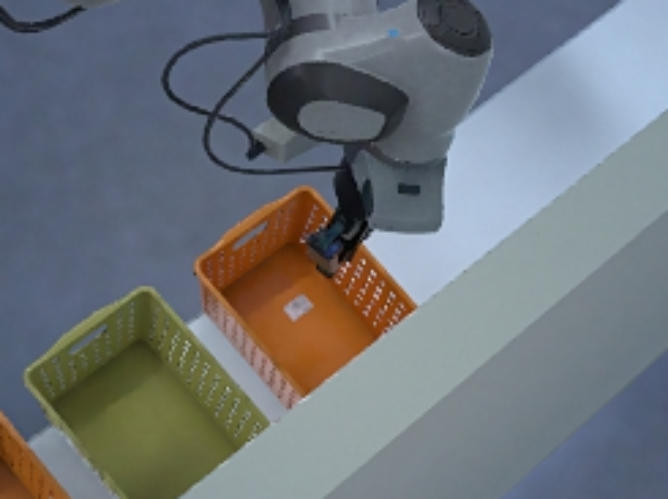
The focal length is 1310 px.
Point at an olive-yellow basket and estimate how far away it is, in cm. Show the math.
Pixel: (113, 432)
Edge pixels: (77, 454), (204, 348)
Size in the image = sqrt((204 - 77)**2 + (454 - 348)**2) = 165 px
True size ~ 17.0 cm
Distance = focal length * true size / size in the image = 1310 * 17.0 / 165 = 135.0 cm
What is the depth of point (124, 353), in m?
1.449
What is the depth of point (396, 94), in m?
1.037
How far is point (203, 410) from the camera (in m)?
1.442
